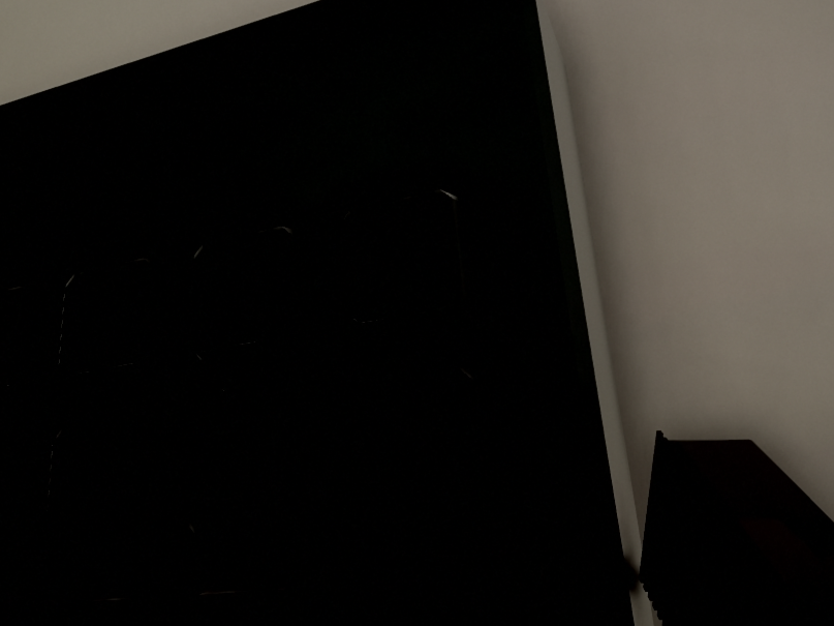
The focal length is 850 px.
lateral correction for the surface at (523, 315) = right
